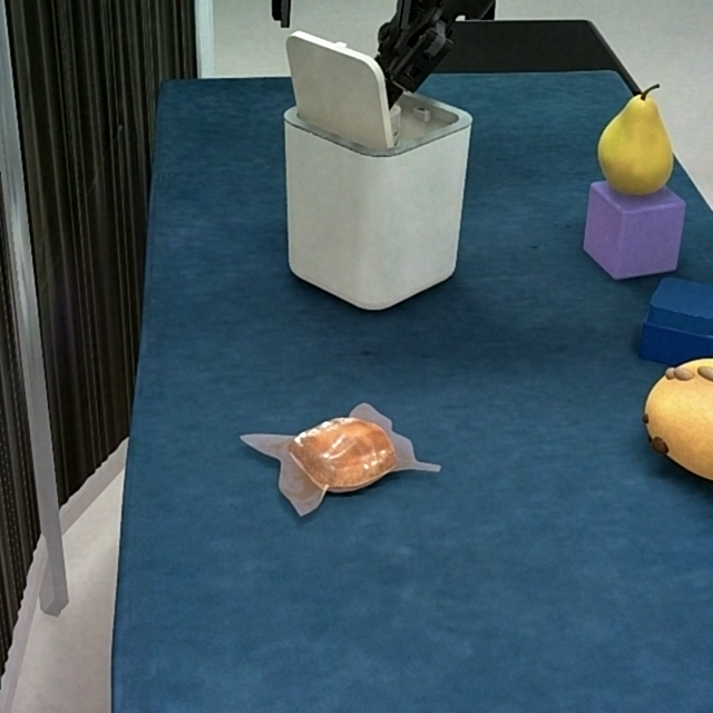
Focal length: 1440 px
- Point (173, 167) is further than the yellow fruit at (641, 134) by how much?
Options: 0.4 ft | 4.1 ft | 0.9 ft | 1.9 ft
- 0.9 ft
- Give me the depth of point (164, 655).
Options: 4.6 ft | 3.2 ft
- 3.2 ft
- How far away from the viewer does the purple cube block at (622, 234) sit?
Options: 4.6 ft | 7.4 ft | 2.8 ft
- 4.6 ft
